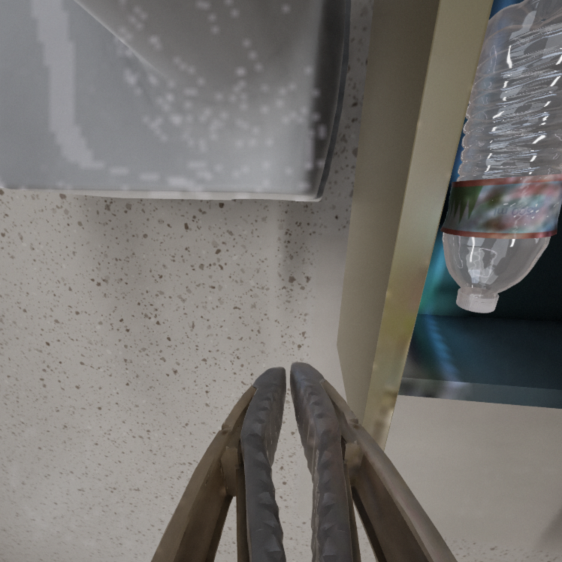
Query: What is the depth separation between the spot at (512, 315) and the spot at (222, 300), the farther of the two?
Result: approximately 42.1 cm
Query: How long would a straight line from the spot at (243, 179) to the spot at (222, 300) be?
Result: approximately 43.7 cm
Query: Find the distance between the spot at (303, 70) and the spot at (199, 191).
Result: approximately 16.7 cm
